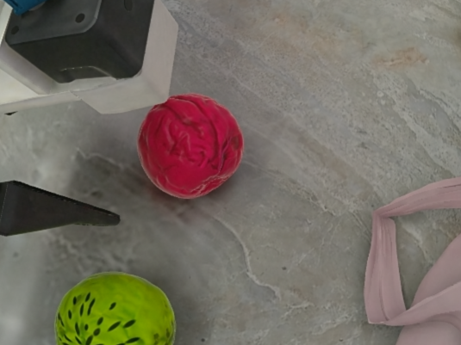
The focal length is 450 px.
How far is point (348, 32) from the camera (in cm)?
36.7
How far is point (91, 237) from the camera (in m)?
0.286
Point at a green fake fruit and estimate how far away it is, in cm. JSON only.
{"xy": [103, 341], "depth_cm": 19.8}
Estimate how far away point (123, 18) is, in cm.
11.5
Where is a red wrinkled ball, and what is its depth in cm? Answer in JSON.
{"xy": [190, 135], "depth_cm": 25.2}
